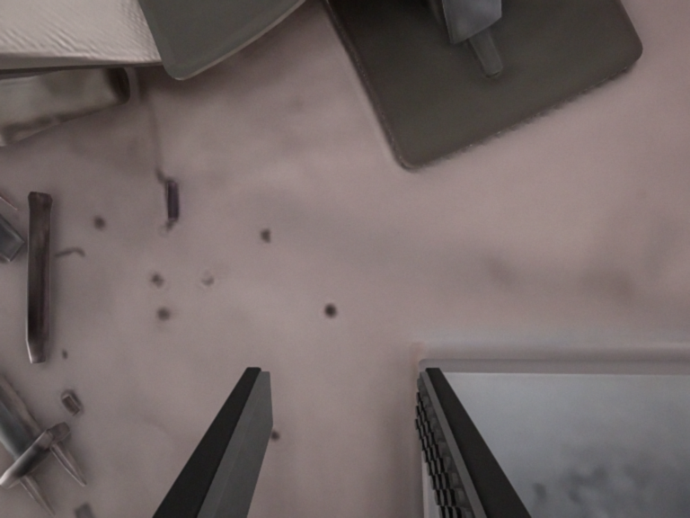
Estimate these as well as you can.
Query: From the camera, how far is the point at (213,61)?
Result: Roughly 12 cm
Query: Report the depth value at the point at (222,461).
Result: Roughly 7 cm
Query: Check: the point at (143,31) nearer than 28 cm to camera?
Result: Yes
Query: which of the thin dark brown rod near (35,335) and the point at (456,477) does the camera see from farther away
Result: The thin dark brown rod near (35,335)
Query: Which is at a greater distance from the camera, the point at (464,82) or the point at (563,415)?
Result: The point at (464,82)
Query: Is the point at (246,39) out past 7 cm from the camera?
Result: Yes
